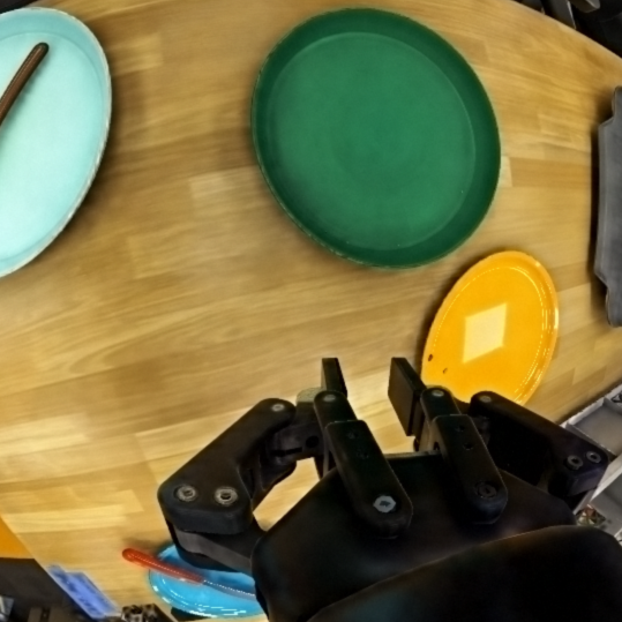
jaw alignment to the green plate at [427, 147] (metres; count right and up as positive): 0.06, 0.13
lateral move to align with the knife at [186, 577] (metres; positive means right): -0.14
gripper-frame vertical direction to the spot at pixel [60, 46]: up
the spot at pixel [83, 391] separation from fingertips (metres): 0.19
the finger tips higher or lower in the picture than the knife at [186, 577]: higher
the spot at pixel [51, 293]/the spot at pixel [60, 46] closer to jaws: spot at pixel [51, 293]
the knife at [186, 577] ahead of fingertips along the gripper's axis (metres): 0.03
